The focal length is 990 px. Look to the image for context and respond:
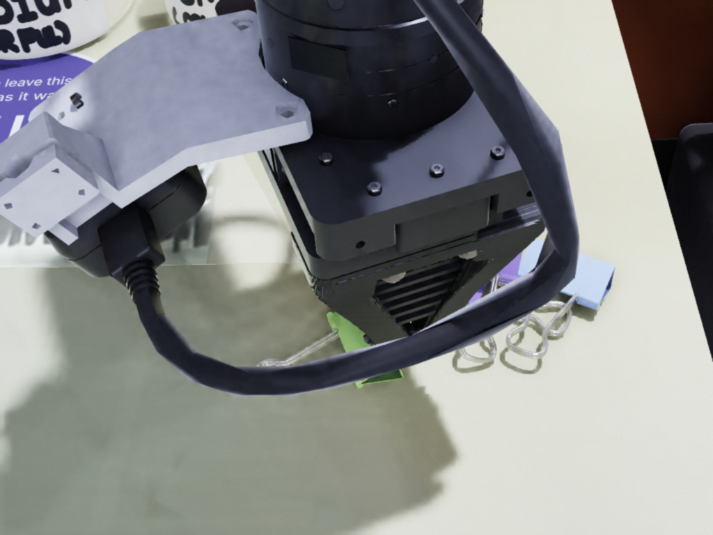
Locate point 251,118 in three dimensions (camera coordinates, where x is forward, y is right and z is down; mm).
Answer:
(242, -26, -37)

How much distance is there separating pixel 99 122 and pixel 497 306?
13.2 cm

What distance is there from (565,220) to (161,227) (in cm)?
14.7

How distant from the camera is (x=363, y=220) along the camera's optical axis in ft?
0.759

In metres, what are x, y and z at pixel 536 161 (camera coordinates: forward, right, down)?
(0.135, 0.024, -0.014)

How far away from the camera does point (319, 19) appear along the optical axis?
0.224 m

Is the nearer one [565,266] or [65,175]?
[565,266]

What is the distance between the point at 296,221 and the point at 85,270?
62 mm

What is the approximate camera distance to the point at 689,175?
833 mm

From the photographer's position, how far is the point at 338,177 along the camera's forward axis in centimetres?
24.0

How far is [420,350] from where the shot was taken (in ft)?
0.605

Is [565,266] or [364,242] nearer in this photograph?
[565,266]

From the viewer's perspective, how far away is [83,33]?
476mm

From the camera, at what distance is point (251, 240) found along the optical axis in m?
0.392

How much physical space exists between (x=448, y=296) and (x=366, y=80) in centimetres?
8.7

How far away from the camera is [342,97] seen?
0.785ft

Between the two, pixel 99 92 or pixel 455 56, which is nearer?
pixel 455 56
